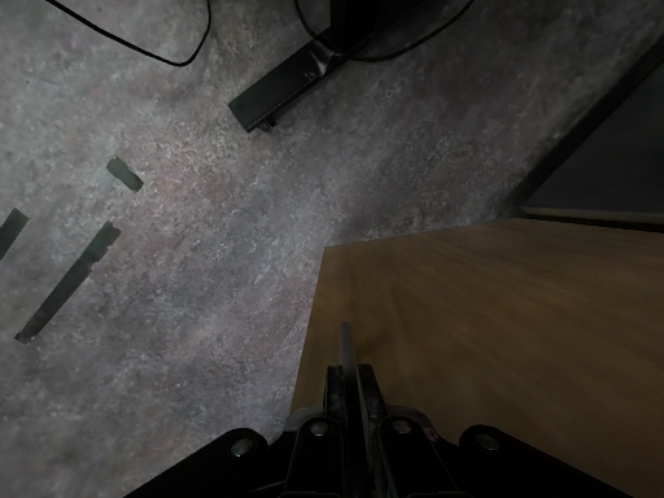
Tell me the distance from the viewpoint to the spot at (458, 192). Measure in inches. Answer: 26.2
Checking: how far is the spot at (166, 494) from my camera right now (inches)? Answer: 1.8
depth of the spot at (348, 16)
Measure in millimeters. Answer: 427
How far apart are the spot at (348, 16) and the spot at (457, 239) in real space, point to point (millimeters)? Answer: 433
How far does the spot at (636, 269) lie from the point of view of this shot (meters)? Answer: 0.235
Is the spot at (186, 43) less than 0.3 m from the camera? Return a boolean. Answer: false
